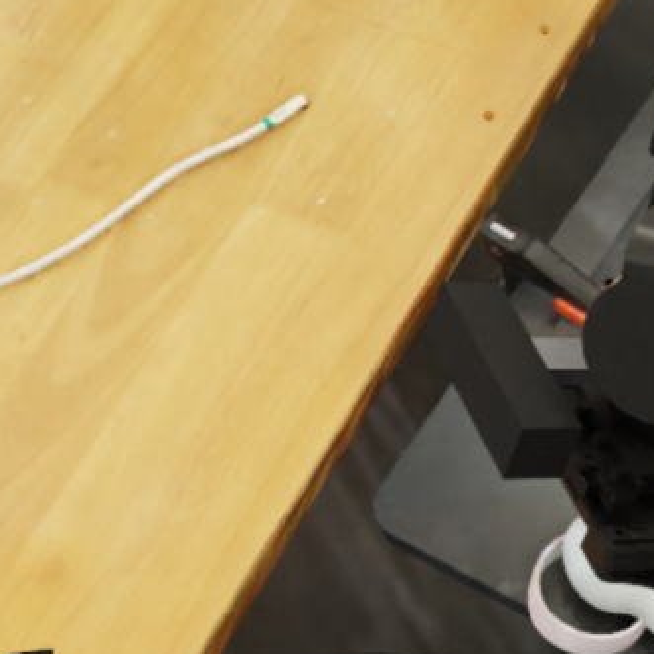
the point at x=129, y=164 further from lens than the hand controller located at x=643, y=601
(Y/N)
Y.

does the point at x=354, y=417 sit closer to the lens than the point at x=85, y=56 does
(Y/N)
Y.

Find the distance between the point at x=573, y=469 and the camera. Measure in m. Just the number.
0.71

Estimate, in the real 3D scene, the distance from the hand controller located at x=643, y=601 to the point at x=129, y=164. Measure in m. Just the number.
0.50

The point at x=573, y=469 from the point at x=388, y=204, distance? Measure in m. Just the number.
0.52

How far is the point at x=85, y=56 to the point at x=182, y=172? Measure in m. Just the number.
0.14

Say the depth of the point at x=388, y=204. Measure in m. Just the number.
1.21

